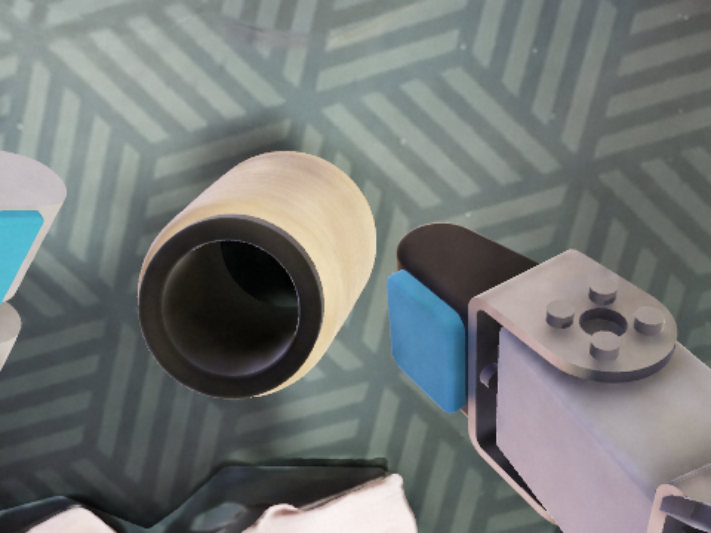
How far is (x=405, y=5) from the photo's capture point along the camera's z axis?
0.745 feet

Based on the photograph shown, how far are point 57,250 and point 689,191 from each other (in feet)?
0.622

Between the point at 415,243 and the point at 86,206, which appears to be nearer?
the point at 415,243

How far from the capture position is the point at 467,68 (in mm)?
229

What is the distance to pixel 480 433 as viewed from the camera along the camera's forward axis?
0.446ft

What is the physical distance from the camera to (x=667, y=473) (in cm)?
9.4

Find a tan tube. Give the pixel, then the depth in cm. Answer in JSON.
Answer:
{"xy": [219, 353], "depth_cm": 15.0}

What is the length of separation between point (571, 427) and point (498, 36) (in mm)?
151

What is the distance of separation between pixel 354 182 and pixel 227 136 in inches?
1.58

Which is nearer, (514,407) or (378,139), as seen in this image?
(514,407)

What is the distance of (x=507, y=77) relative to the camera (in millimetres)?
230

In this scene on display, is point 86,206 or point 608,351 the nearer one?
point 608,351

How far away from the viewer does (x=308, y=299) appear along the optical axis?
0.424ft

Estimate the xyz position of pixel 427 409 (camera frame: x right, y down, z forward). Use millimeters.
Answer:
(22, 44, 244)

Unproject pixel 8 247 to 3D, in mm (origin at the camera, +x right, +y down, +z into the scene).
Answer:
(-59, -3, 131)

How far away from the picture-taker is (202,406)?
0.803ft

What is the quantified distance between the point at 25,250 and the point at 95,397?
0.121 m

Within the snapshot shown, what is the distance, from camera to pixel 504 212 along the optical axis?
0.772 feet
